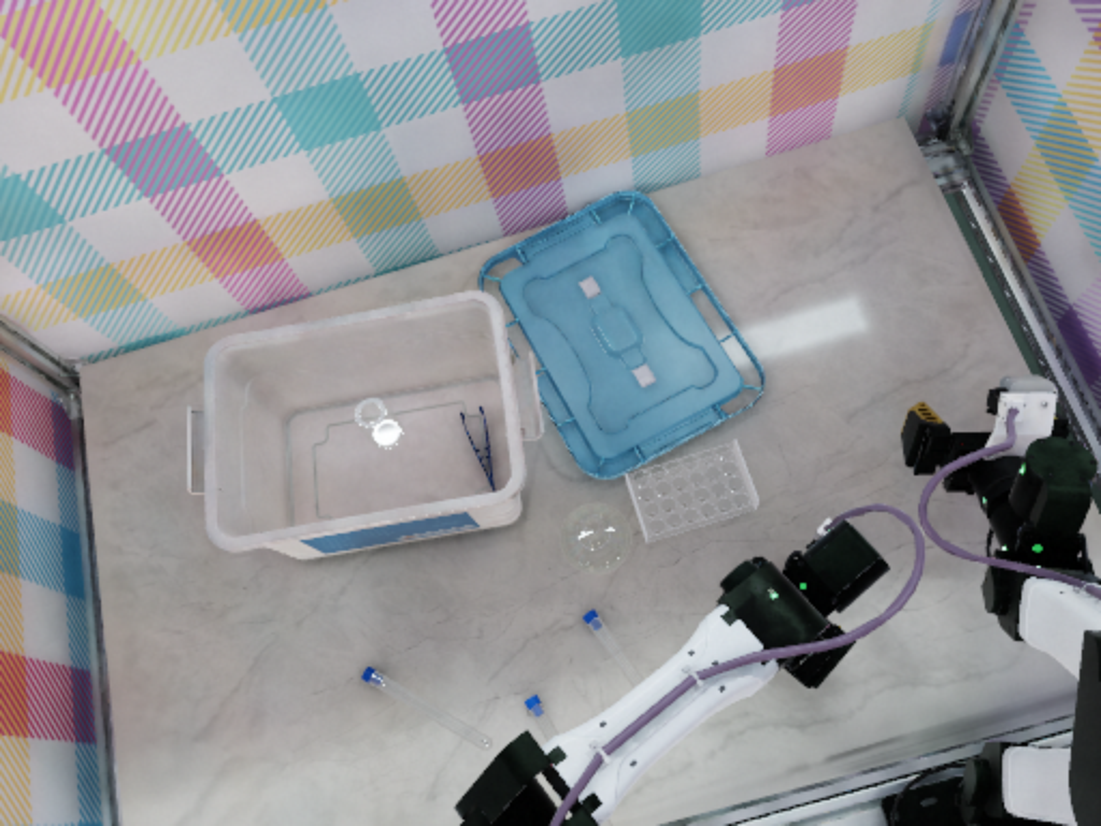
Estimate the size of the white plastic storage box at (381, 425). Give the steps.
True size: about 37.7 cm
Opposite edges: (187, 459), (539, 399)
Size in the image = sqrt((539 - 187)^2 + (459 - 399)^2) = 357 px
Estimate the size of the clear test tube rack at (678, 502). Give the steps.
True size: about 13.2 cm
Opposite edges: (635, 509), (749, 473)
Size in the image = sqrt((749 - 635)^2 + (509 - 473)^2) = 120 px
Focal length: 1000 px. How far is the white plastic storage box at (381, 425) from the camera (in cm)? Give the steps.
Distance from the camera = focal length * true size / size in the image = 1000 * 37.7 / 357 = 105.6 cm
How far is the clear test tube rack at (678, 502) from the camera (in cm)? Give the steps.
Distance from the camera = focal length * true size / size in the image = 1000 * 13.2 / 120 = 110.0 cm
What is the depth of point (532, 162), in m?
1.167
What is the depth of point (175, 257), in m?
1.159
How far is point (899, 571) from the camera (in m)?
1.072
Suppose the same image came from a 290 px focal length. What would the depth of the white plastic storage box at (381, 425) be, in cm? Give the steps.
Distance from the camera = focal length * true size / size in the image = 290 * 37.7 / 357 = 30.6 cm
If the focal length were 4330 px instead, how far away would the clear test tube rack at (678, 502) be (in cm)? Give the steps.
Distance from the camera = focal length * true size / size in the image = 4330 * 13.2 / 120 = 476.3 cm
